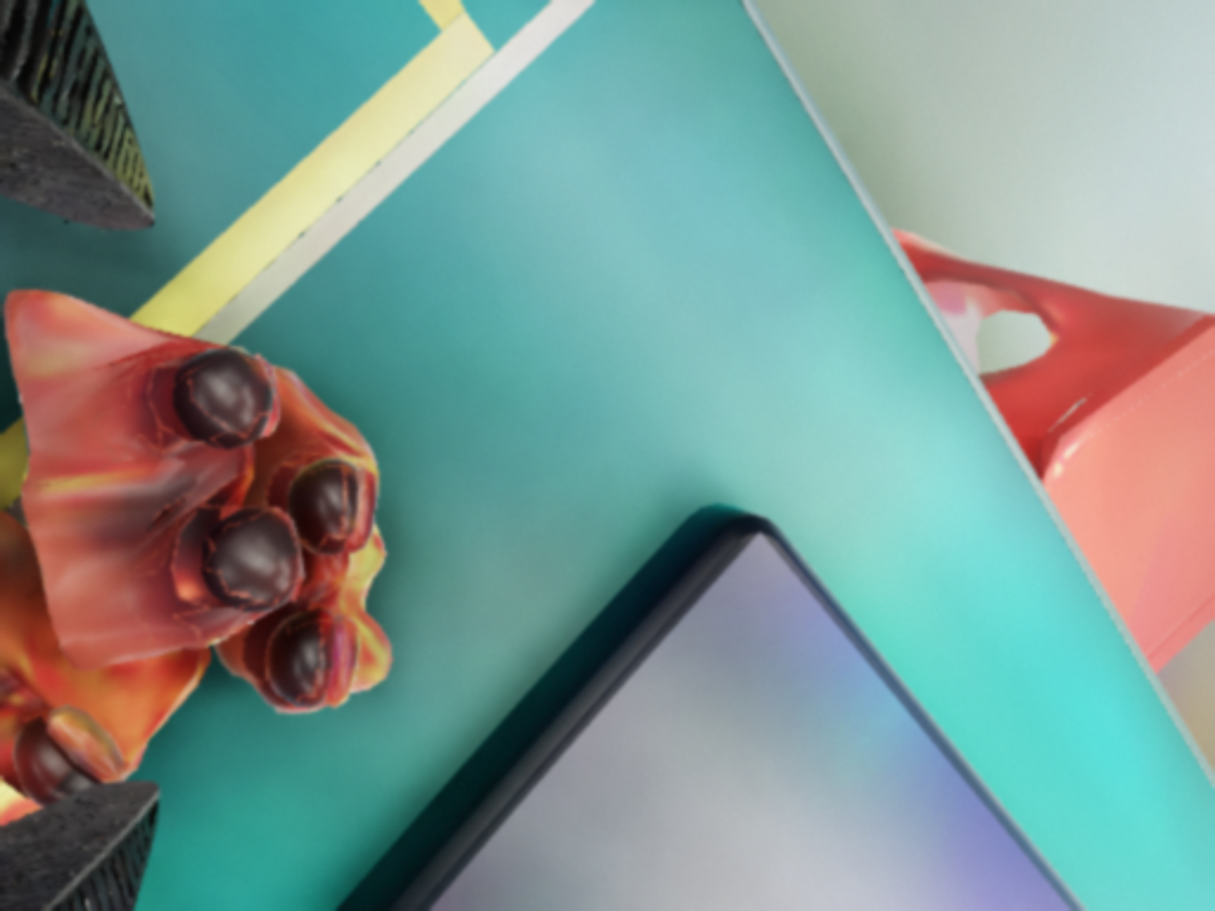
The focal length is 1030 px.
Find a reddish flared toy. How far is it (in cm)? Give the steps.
Position in the image: (164, 553)
Endpoints: (132, 320), (179, 649)
Size in the image = √((179 - 132)² + (649 - 320)²) = 332 px
Physical size ≈ 6.3 cm
Depth = focal length · physical size / size in the image = 1030 · 6.3 / 332 = 19.5 cm
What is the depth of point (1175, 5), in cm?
152.6
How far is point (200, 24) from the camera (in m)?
0.220
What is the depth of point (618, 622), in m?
0.283
